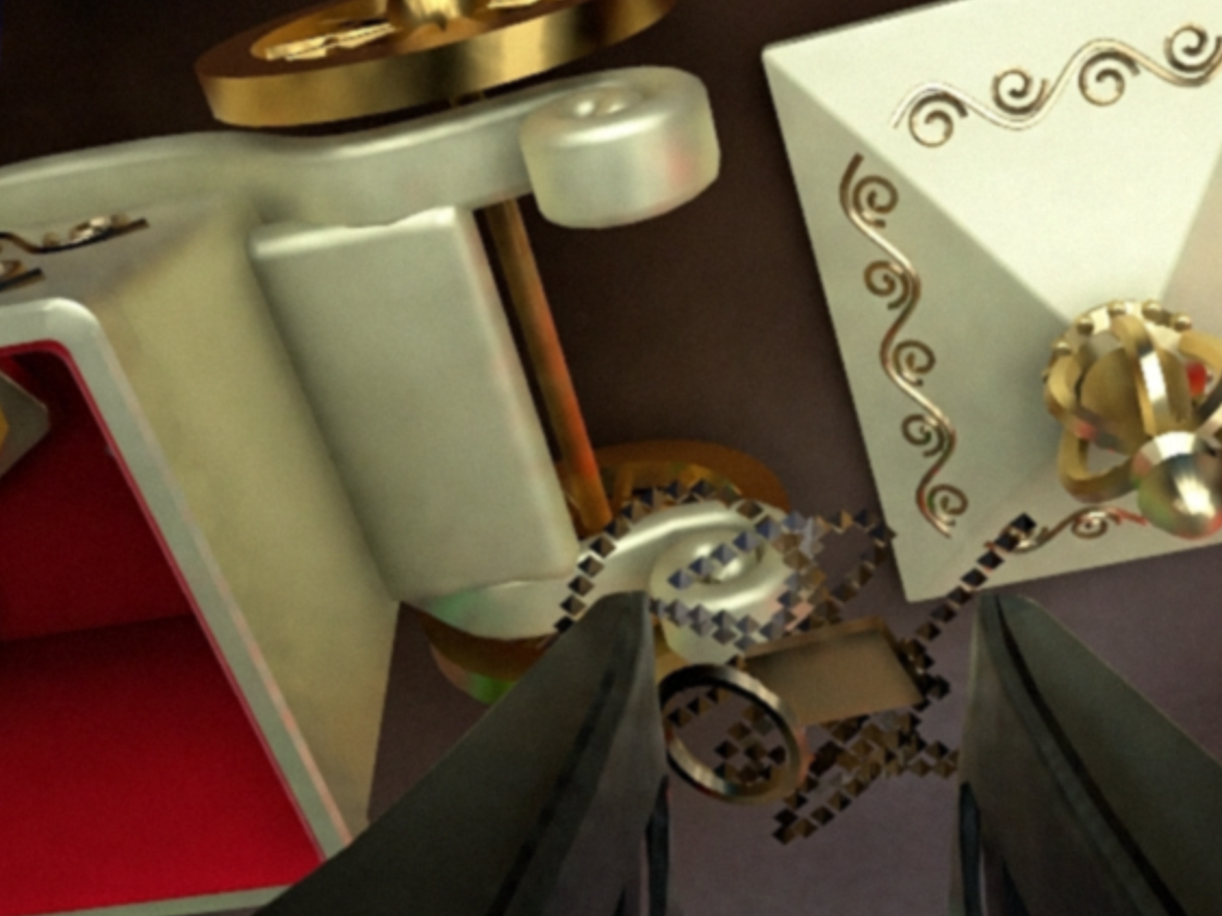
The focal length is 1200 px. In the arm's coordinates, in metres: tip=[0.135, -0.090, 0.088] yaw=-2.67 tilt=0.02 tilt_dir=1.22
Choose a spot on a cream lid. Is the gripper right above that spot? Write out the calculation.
Cream lid: at (1118, 331)
Spot straight below the gripper: (798, 181)
Offset right in the picture ≈ 0.039 m
Offset up in the picture ≈ -0.007 m
Picture right, in the arm's axes = (cos(yaw), sin(yaw)) = (cos(-2.67), sin(-2.67)) = (-0.891, -0.454)
Picture up, in the arm's axes = (-sin(yaw), cos(yaw)) = (0.454, -0.891)
Move = offset right × picture right + offset up × picture up = 0.039 × (-0.891, -0.454) + (-0.007) × (0.454, -0.891) = (-0.038, -0.011) m
Goal = tip + move = (0.135, -0.090) + (-0.038, -0.011) = (0.097, -0.101) m
Length of the move = √((-0.038)² + (-0.011)²) = 0.040 m
Lined up (within 0.02 m)? 0.040 ≥ 0.02, so no
